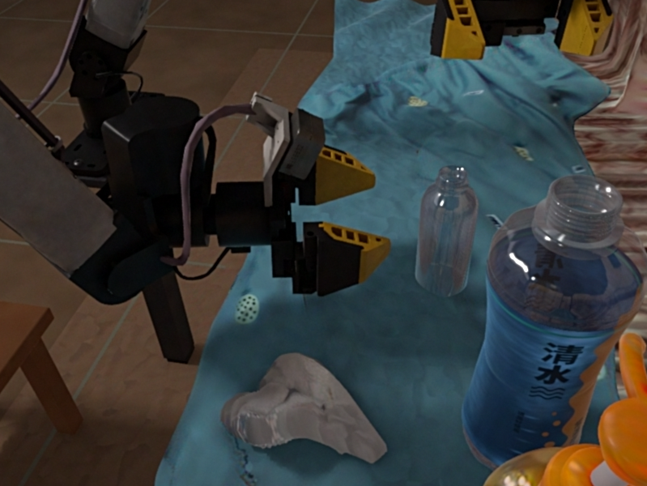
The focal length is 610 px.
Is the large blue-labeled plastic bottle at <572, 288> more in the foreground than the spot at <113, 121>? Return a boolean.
True
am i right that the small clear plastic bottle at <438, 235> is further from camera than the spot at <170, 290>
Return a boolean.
False
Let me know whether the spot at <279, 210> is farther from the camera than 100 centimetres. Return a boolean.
False
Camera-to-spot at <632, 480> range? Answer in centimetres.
17.4
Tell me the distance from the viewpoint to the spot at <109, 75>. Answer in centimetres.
73.6
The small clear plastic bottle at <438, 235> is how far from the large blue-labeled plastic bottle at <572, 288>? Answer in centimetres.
23.1
